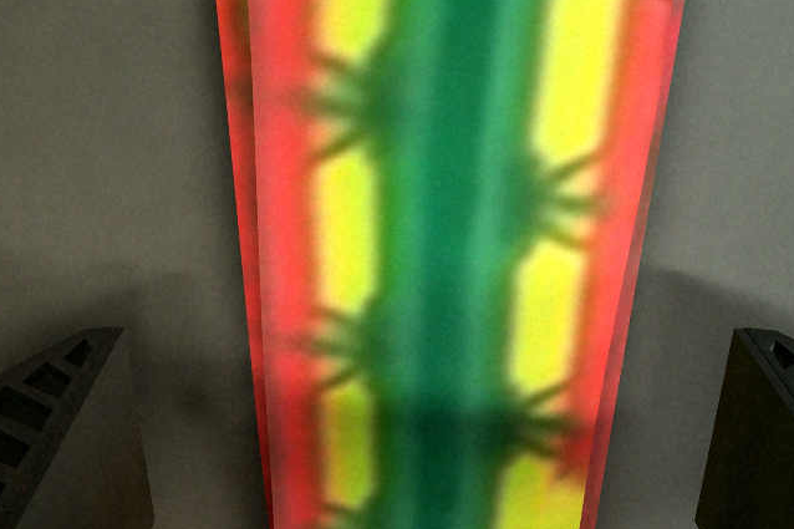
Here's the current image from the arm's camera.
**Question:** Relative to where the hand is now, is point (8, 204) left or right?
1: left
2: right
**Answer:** 1

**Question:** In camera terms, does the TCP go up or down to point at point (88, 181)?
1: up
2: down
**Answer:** 1

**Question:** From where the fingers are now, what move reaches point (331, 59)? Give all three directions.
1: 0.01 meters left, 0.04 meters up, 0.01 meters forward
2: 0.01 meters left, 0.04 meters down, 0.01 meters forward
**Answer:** 1

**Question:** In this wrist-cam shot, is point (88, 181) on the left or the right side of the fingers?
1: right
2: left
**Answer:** 2

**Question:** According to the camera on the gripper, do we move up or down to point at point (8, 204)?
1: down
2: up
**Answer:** 2

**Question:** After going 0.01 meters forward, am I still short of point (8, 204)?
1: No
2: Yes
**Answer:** 2

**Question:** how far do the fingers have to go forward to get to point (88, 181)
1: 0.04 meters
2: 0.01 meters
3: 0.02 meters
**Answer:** 3

